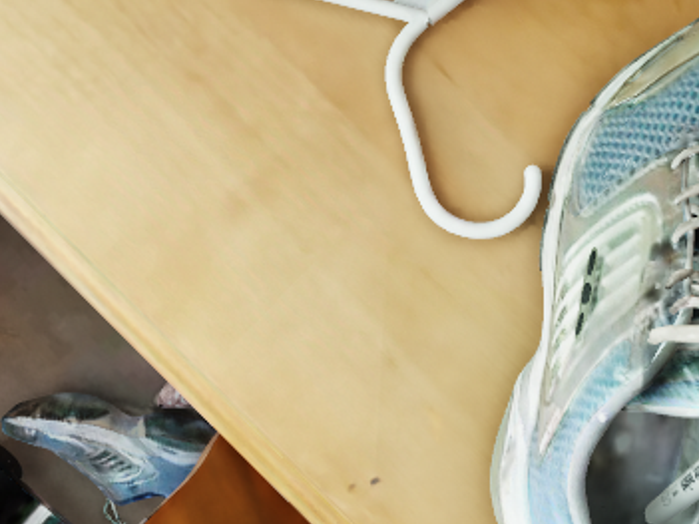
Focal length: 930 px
Please identify which of the marker at (664, 507) and the shoe at (154, 455) is nearest the camera. Reply in plain English.
The marker is nearer.
Report the depth value at the white clothes hanger at (399, 8). Reply in plain English.
Looks like 0.43 metres.
Is the surface at (241, 469) more than 0.3 metres from where the picture was taken?
yes
For my depth test, please say which of the surface at (656, 303) and the surface at (102, 16) is the farther object. Reply in plain English.
The more distant is the surface at (102, 16).
